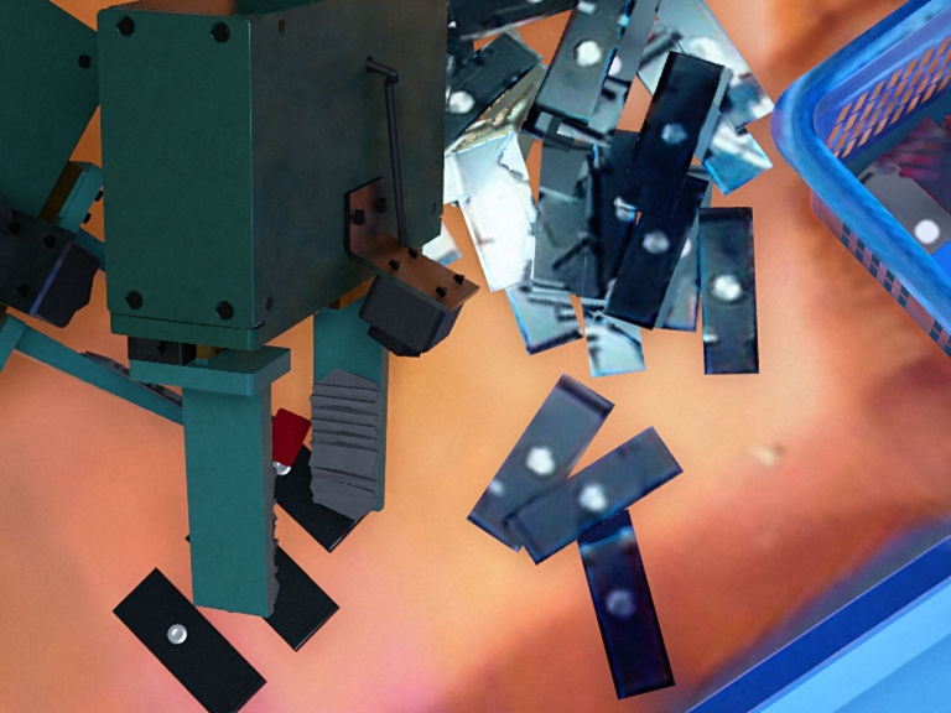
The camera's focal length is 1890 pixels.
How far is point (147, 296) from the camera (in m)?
0.504
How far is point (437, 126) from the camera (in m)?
0.616
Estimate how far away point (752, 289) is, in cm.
67.8
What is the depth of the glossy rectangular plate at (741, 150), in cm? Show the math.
Physical span ~ 2.1 cm
Opposite edges: (702, 164), (747, 130)
Span in pixels = sqrt((747 - 702)**2 + (164 - 130)**2) = 56 px
Distance from the camera = focal length * physical span / span in pixels = 1890 * 2.1 / 56 = 70.9 cm
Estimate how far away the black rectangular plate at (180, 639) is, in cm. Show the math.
Physical span ~ 5.8 cm
Opposite edges: (133, 589), (245, 704)
Span in pixels = sqrt((245 - 133)**2 + (704 - 589)**2) = 161 px
Distance from the camera = focal length * physical span / span in pixels = 1890 * 5.8 / 161 = 68.1 cm
